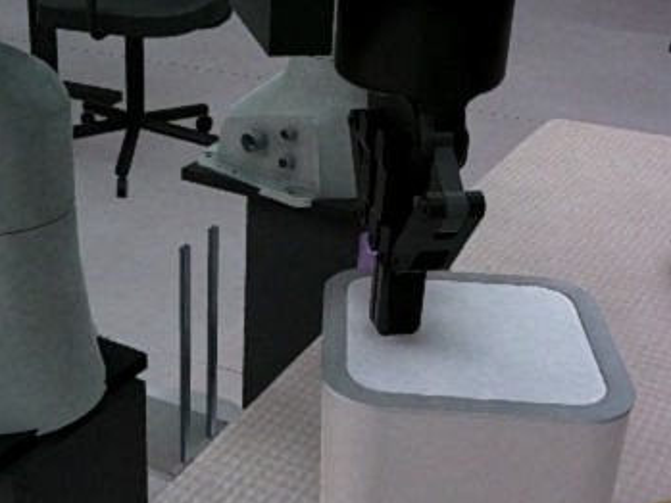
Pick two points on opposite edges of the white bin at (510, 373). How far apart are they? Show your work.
Actual span: about 13.1 cm
Edges: (321, 471), (614, 485)
Span in the image = sqrt((614 - 321)^2 + (485 - 471)^2) = 293 px
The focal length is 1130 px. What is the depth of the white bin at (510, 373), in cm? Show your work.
Depth = focal length * actual span / span in the image = 1130 * 13.1 / 293 = 50.5 cm
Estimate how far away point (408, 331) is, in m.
0.55
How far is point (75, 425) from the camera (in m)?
0.77
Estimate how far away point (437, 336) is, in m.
0.55
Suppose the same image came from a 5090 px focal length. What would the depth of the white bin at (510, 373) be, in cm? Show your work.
Depth = focal length * actual span / span in the image = 5090 * 13.1 / 293 = 227.6 cm
